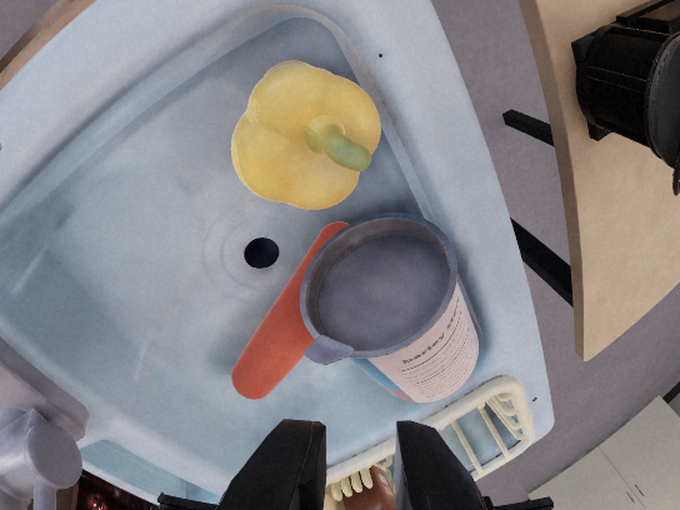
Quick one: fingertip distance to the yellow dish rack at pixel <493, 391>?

around 0.117m

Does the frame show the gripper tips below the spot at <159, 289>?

yes

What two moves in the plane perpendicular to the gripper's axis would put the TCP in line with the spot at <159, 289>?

0.105m to the left, then 0.033m up

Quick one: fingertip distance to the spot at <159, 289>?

around 0.131m

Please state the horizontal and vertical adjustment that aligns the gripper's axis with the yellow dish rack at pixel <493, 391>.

0.073m to the right, then 0.028m down

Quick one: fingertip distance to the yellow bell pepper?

around 0.102m

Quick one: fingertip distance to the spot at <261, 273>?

around 0.110m

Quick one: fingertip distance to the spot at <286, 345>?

around 0.082m

